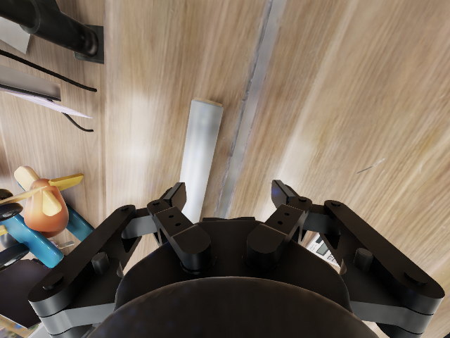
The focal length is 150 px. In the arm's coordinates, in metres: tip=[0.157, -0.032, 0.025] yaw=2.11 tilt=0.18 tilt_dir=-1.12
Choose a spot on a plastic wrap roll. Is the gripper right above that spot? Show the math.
Plastic wrap roll: at (193, 172)
Spot straight below the gripper: (239, 162)
Offset right in the image ≈ -0.065 m
Offset up in the image ≈ -0.005 m
Image right, in the arm's axes = (cos(yaw), sin(yaw)) = (cos(2.11), sin(2.11)) = (-0.513, 0.858)
Image up, in the arm's axes = (-sin(yaw), cos(yaw)) = (-0.858, -0.513)
Move = offset right × image right + offset up × image up = -0.065 × (-0.513, 0.858) + (-0.005) × (-0.858, -0.513) = (0.038, -0.053) m
Goal = tip + move = (0.157, -0.032) + (0.038, -0.053) = (0.195, -0.085) m
Distance to move = √(0.038² + (-0.053)²) = 0.065 m
Lined up (within 0.02 m)? 0.065 ≥ 0.02, so no
